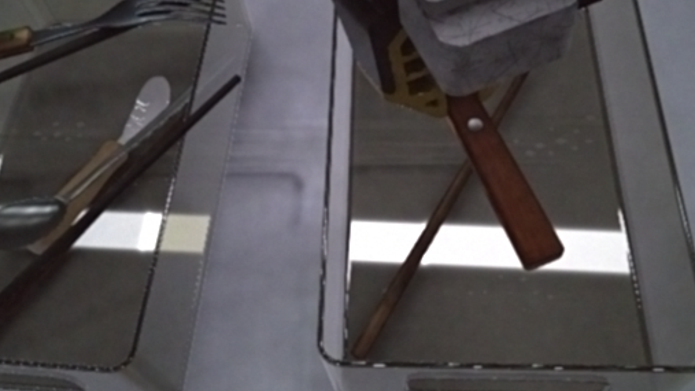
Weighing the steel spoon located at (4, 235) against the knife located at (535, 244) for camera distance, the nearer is the knife.
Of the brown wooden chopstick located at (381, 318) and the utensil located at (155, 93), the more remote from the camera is the utensil.
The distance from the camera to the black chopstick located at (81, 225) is 36.6 cm.
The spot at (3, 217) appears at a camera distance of 40.6 cm.
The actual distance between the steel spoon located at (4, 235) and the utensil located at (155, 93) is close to 12.3 cm.
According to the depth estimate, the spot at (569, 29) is 21.3 cm from the camera.
